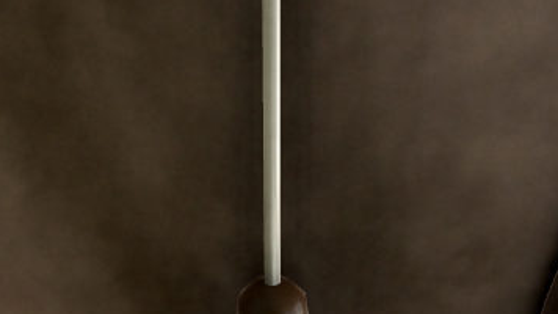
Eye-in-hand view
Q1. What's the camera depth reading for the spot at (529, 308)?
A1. 5.5 inches.

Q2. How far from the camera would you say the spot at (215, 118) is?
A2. 4.9 inches.

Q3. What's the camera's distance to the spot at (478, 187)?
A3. 5.1 inches.

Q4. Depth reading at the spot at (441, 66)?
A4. 4.8 inches.

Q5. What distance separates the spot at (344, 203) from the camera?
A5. 5.2 inches.

